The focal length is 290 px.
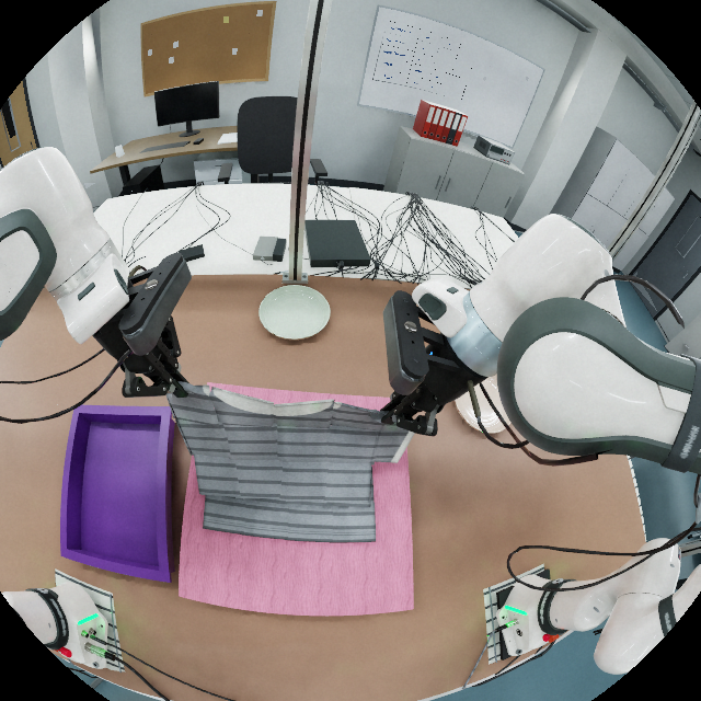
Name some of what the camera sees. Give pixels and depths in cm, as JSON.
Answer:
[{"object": "flat black box", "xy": [352, 248], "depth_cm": 98.5}, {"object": "pink board", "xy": [342, 574], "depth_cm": 40.7}, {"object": "black cables", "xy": [405, 275], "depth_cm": 98.1}, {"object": "purple tub", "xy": [131, 487], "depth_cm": 47.4}, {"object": "green plate", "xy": [307, 315], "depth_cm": 81.4}]

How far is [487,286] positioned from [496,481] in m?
0.586

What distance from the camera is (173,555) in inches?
16.58

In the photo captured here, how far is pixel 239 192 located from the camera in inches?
47.18

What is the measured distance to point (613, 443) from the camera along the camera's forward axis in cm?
11.1

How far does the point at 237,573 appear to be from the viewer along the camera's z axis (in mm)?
376

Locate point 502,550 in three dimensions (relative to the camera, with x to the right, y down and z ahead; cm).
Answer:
(36.3, 47.9, 52.2)

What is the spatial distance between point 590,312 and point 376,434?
0.394m

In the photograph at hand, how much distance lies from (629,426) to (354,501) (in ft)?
1.507

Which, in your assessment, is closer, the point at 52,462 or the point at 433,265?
the point at 52,462

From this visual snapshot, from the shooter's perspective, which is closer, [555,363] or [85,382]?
[555,363]

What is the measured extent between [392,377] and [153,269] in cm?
27.3

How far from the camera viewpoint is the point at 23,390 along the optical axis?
49.8 centimetres

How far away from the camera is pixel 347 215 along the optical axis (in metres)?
1.178

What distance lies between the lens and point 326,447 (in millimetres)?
472

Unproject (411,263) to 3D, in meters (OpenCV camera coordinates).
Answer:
(0.227, -0.325, 1.047)

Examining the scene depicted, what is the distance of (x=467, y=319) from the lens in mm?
269

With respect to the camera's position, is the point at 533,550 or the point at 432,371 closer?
the point at 432,371
